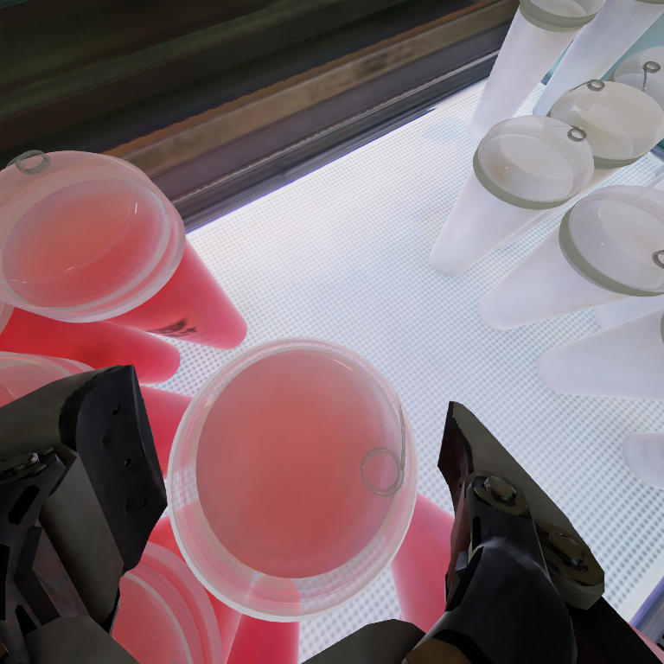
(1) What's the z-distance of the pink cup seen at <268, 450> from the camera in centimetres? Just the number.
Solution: 7.4
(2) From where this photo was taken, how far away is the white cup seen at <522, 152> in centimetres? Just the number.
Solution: 17.7
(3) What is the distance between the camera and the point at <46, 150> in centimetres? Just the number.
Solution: 24.2
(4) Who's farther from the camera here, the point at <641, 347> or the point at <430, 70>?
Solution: point at <430, 70>
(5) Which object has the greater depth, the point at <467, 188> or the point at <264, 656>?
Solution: point at <467, 188>
